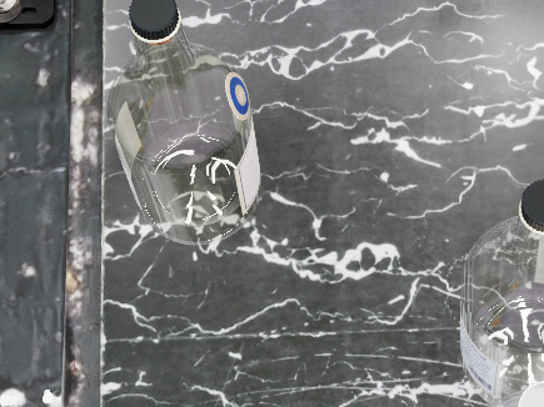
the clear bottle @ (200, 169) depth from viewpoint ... 1.25 meters
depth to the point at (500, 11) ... 1.42 meters
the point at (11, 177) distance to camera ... 1.40 meters
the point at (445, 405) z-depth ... 1.31 meters
